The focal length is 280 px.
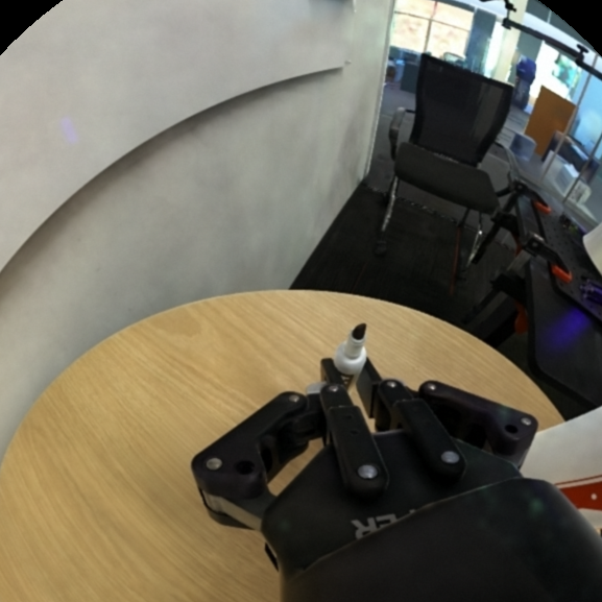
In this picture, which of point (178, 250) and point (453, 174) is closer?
point (178, 250)

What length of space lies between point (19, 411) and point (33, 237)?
0.712 ft

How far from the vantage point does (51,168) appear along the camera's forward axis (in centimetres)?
17.0

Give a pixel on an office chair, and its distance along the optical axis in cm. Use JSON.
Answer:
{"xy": [459, 99], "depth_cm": 95.9}

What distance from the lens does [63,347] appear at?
10.72 inches

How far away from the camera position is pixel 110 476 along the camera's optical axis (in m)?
0.175

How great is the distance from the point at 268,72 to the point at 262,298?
1.408 ft

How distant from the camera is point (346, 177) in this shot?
4.402ft

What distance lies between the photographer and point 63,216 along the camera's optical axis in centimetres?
22.5

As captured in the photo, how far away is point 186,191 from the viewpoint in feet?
1.335

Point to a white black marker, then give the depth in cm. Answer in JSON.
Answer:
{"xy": [346, 354], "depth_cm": 13.7}

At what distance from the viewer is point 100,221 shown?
27.9cm

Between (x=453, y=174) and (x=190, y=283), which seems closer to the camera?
(x=190, y=283)

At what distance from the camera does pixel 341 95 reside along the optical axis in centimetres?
81.0

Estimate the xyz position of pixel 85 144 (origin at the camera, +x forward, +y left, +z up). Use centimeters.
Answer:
(19.3, 21.1, 16.4)

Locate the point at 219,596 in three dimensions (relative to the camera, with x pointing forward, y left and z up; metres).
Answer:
(0.123, 0.065, -0.225)

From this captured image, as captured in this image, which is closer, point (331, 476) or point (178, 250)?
point (331, 476)

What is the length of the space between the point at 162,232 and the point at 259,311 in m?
0.241

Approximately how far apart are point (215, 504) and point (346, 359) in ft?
0.303
